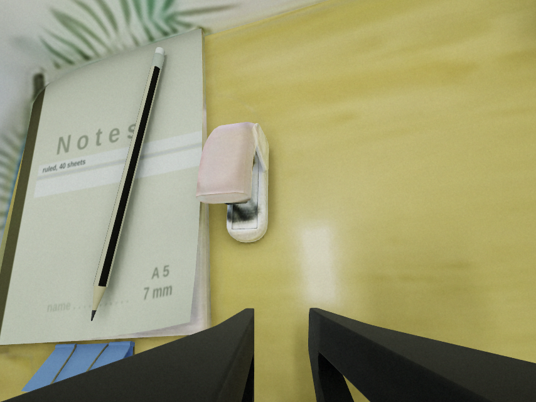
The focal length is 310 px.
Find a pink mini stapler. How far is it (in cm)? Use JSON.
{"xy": [235, 165], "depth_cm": 13.8}
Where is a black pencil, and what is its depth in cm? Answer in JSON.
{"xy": [119, 203], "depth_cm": 18.6}
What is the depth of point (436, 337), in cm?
13.7
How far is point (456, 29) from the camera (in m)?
0.180
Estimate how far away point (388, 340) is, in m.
0.049
